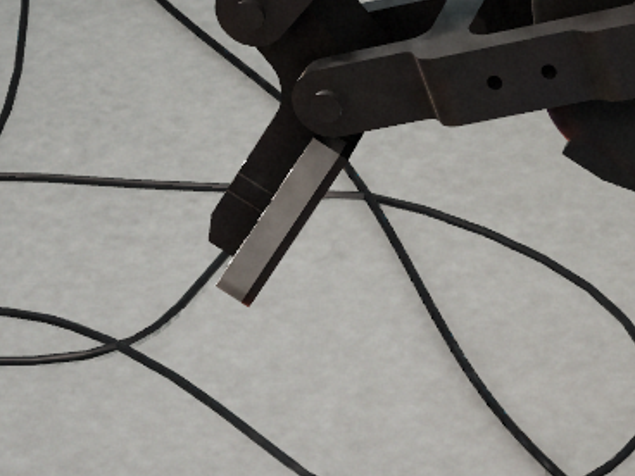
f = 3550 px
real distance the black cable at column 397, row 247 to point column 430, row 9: 1052 mm
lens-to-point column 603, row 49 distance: 533 mm
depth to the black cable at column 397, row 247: 1620 mm
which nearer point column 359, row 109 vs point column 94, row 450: point column 359, row 109
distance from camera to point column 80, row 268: 1626 mm
